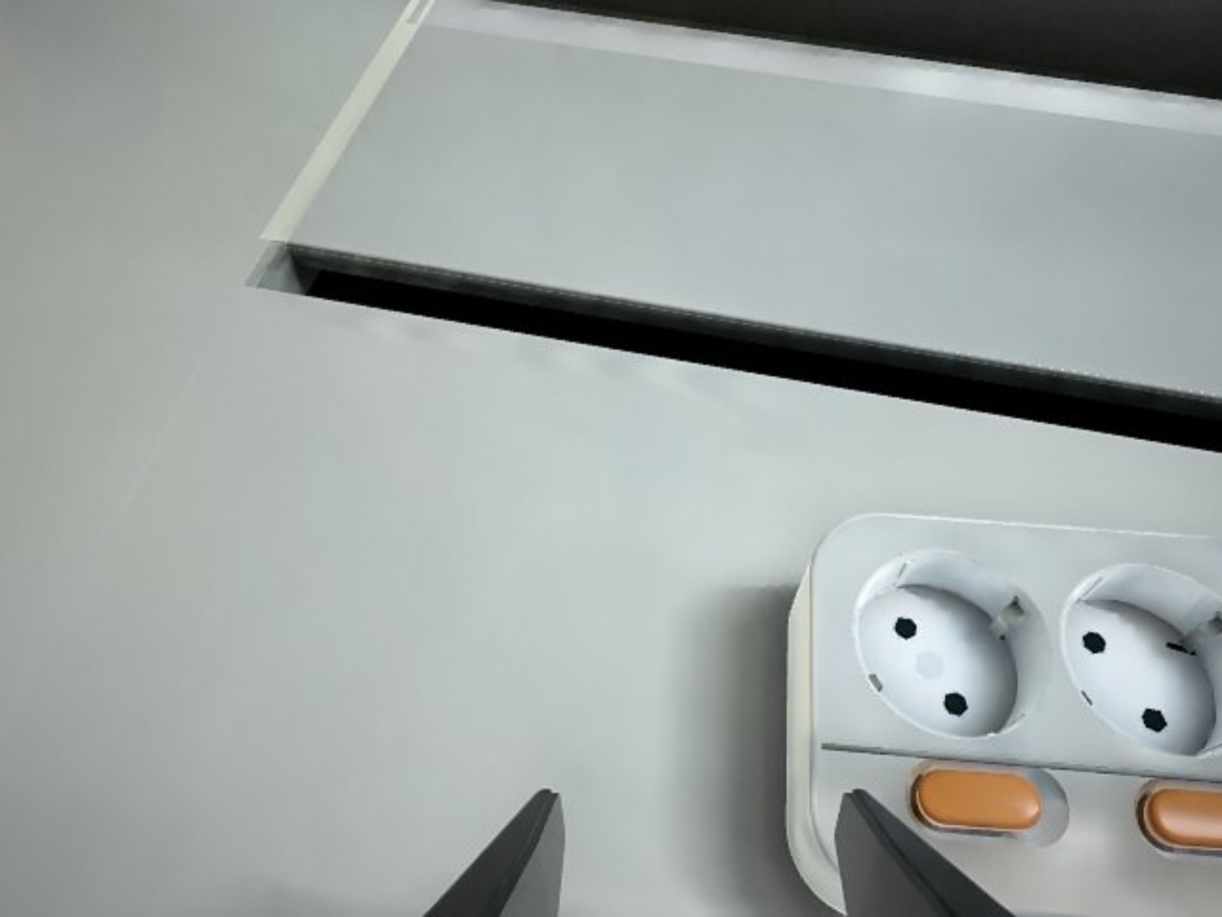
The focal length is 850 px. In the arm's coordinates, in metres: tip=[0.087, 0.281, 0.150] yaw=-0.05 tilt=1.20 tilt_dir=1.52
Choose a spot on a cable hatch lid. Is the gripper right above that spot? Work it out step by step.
Cable hatch lid: at (1138, 230)
Going straight down, the gripper lands at: (680, 873)
Gap right in the image ≈ 0.159 m
Gap up in the image ≈ 0.200 m
Image right, in the arm's axes = (cos(yaw), sin(yaw)) = (cos(-0.05), sin(-0.05)) = (0.999, -0.050)
Image up, in the arm's axes = (-sin(yaw), cos(yaw)) = (0.050, 0.999)
Move = gap right × image right + gap up × image up = 0.159 × (0.999, -0.050) + 0.200 × (0.050, 0.999) = (0.169, 0.192) m
New position = tip + move = (0.087, 0.281) + (0.169, 0.192) = (0.256, 0.473) m
Length of the move = √(0.169² + 0.192²) = 0.256 m
Lined up (within 0.02 m)? 0.256 ≥ 0.02, so no
